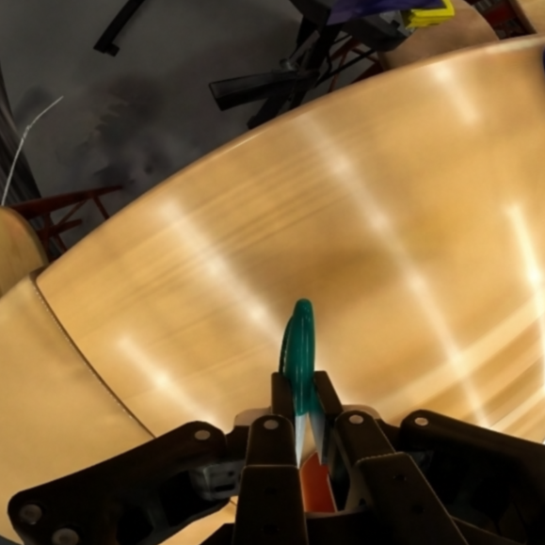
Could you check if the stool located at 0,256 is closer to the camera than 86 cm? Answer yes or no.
Yes
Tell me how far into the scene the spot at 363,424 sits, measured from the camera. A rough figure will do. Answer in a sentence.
The camera is 7 cm from the spot at 363,424.
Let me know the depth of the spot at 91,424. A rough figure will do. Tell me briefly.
Depth: 18 cm.
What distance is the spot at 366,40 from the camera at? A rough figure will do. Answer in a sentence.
It's roughly 16 cm from the lens.
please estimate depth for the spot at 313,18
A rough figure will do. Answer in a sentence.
I'd say 16 cm.
